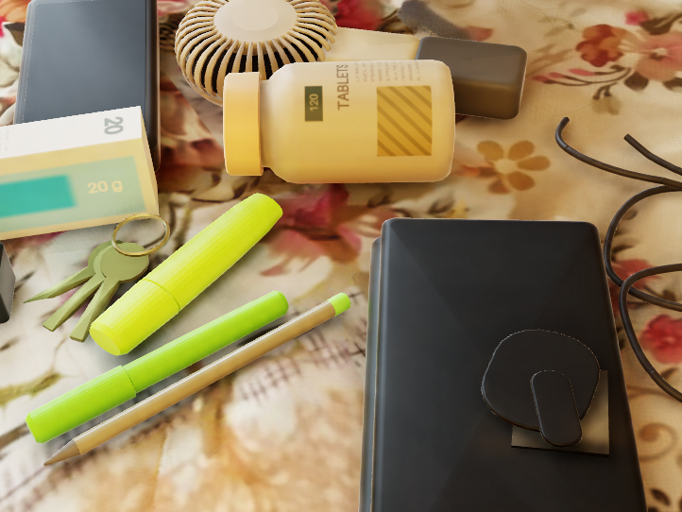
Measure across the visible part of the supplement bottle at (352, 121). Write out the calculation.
True span ≈ 8.7 cm
Endpoints: (259, 123), (455, 120)
Span in pixels = √((455 − 259)² + (123 − 120)²) = 196 px
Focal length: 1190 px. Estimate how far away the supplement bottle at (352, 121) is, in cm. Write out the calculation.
Depth = focal length × true span ÷ span in pixels = 1190 × 8.7 ÷ 196 = 52.8 cm
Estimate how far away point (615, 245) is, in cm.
52.6
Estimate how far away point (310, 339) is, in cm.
48.7
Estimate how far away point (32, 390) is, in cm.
48.5
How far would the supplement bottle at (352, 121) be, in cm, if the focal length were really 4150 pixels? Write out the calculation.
Depth = focal length × true span ÷ span in pixels = 4150 × 8.7 ÷ 196 = 184.2 cm
